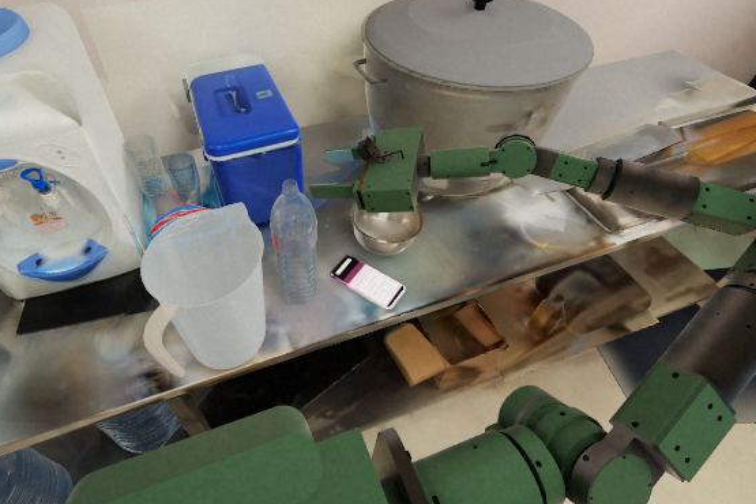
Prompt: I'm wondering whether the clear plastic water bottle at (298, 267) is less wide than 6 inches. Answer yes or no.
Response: Yes.

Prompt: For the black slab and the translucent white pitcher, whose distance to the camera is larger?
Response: The black slab.

